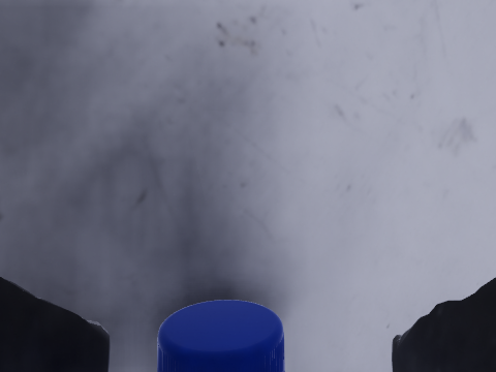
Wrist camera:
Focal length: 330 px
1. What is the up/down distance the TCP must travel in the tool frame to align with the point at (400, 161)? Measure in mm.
up by 31
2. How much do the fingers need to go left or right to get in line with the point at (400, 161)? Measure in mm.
right by 57
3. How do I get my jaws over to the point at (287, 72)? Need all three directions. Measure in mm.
right by 12, then up by 62, then forward by 50
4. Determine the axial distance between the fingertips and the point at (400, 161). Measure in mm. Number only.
62
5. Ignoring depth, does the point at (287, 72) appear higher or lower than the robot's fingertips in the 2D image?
higher
